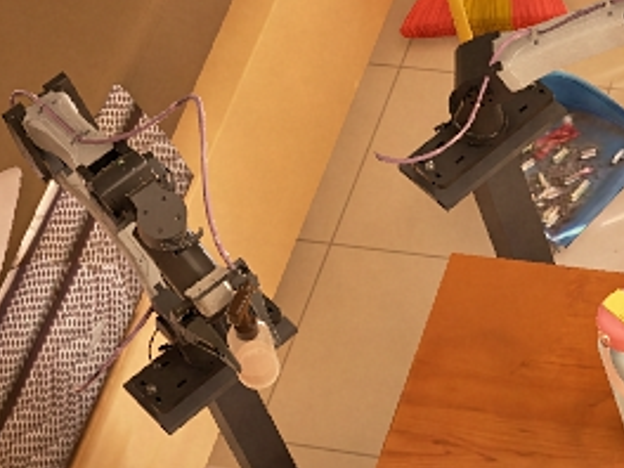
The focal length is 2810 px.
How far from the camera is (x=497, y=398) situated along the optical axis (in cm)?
342.4

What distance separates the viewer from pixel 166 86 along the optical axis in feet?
13.722

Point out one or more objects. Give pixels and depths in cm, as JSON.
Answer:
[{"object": "clear spray bottle", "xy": [261, 362], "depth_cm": 321.6}]

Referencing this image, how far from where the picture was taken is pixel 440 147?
3642 mm

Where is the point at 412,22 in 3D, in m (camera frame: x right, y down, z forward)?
(0.168, -0.355, 4.703)

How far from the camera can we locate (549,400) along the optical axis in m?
3.401

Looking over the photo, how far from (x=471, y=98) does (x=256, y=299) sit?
19.02 inches

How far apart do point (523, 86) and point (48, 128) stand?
1.992 feet

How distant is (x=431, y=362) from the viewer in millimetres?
3483

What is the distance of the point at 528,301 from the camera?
137.72 inches

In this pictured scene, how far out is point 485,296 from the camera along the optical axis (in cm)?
352.0

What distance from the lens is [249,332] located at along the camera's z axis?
3.167m

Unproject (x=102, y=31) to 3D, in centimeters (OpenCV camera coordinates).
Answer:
(-30.4, -29.4, 410.1)
